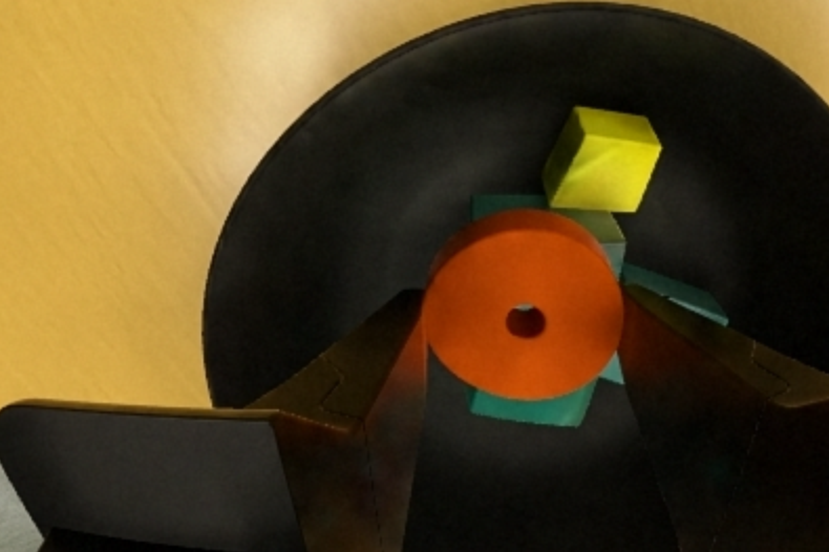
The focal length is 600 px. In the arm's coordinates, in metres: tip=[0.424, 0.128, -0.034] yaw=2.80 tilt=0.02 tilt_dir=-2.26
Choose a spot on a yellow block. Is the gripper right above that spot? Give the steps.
Yellow block: pixel (609, 160)
Spot straight below the gripper: (496, 246)
Error right in the picture ~ 0.031 m
Error up in the picture ~ 0.018 m
Picture right, in the arm's axes = (cos(yaw), sin(yaw)) = (cos(2.80), sin(2.80)) = (-0.942, 0.335)
Picture up, in the arm's axes = (-sin(yaw), cos(yaw)) = (-0.335, -0.942)
Move = error right * picture right + error up * picture up = 0.031 * (-0.942, 0.335) + 0.018 * (-0.335, -0.942) = (-0.035, -0.007) m
New position = tip + move = (0.424, 0.128) + (-0.035, -0.007) = (0.389, 0.121) m
Length of the move = sqrt((-0.035)**2 + (-0.007)**2) = 0.036 m
Lined up (within 0.02 m)? 0.036 >= 0.02, so no
